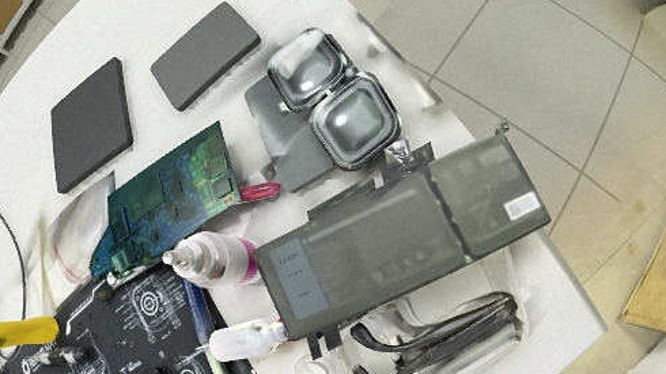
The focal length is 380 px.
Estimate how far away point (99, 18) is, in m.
0.399
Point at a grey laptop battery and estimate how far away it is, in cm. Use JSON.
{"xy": [460, 200], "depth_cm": 25.9}
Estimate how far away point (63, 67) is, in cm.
39.6
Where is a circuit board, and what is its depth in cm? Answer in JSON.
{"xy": [197, 174], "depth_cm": 31.2}
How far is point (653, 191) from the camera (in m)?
1.079
